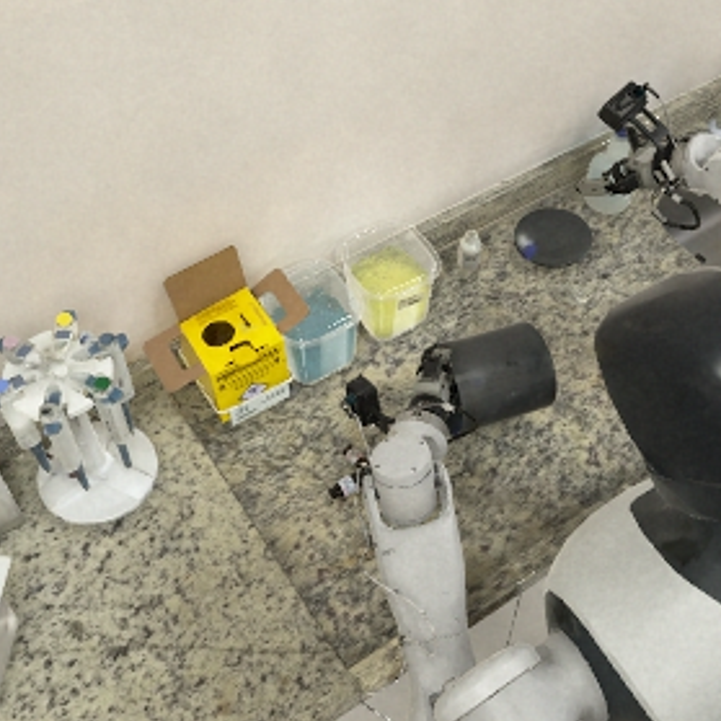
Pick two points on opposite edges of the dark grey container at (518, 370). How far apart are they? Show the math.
Real size ≈ 13.2 cm
Opposite edges: (487, 331), (511, 418)
Size in the image = √((511 - 487)² + (418 - 331)²) = 90 px
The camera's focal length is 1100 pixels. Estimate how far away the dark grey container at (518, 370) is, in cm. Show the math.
Distance from the camera = focal length × real size / size in the image = 1100 × 13.2 / 90 = 161.3 cm
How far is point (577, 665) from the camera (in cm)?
103.8
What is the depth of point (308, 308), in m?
1.582
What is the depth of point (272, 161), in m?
1.514
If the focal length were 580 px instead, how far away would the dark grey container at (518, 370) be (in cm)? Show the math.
Distance from the camera = focal length × real size / size in the image = 580 × 13.2 / 90 = 85.1 cm
